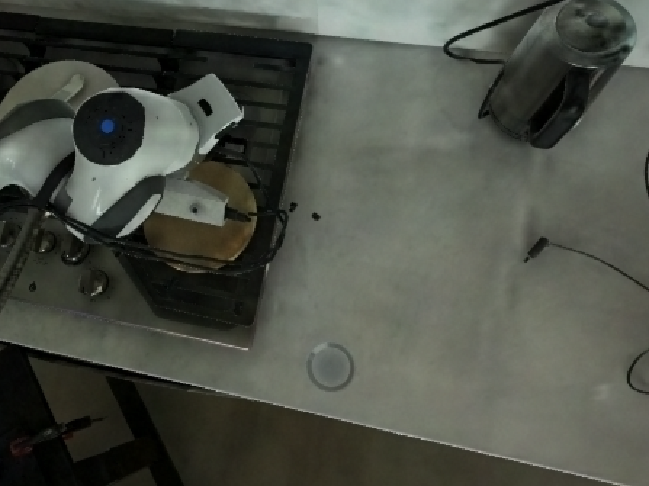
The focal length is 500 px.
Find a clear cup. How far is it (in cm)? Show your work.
Location: (330, 370)
Opposite edges: (330, 340), (330, 392)
Apparent size = 392 - 340 = 52 px
True size ≈ 7.1 cm
Distance = focal length · true size / apparent size = 500 · 7.1 / 52 = 68.3 cm
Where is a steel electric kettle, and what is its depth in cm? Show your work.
Location: (559, 57)
Opposite edges: (524, 37), (599, 92)
Apparent size = √((599 - 524)² + (92 - 37)²) = 93 px
True size ≈ 12.3 cm
Distance = focal length · true size / apparent size = 500 · 12.3 / 93 = 66.1 cm
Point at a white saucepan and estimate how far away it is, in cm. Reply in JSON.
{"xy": [18, 260], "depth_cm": 68.2}
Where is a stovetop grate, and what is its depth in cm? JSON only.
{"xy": [131, 35], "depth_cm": 89.3}
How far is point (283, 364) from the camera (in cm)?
75.8
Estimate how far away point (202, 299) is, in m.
0.82
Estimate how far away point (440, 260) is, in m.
0.77
